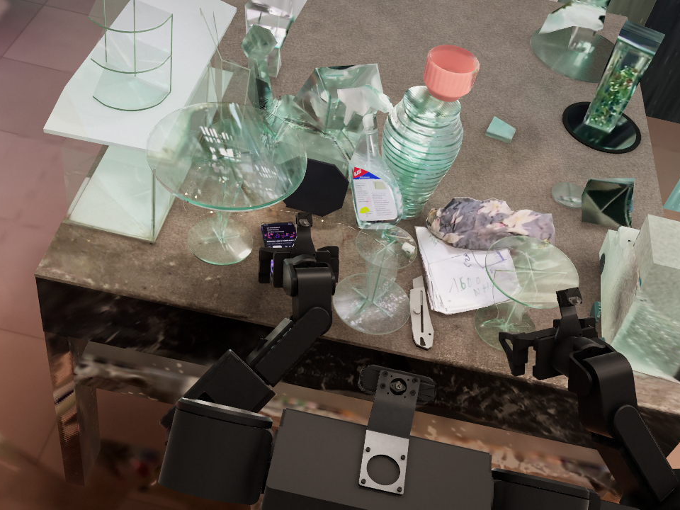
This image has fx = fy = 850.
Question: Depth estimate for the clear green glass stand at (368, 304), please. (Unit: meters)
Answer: It's 1.61 metres away.

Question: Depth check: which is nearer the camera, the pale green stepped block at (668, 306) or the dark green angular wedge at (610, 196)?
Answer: Looks like the pale green stepped block.

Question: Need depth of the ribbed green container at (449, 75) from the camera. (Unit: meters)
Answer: Estimated at 1.60 metres.

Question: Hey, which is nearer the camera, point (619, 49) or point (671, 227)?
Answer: point (671, 227)

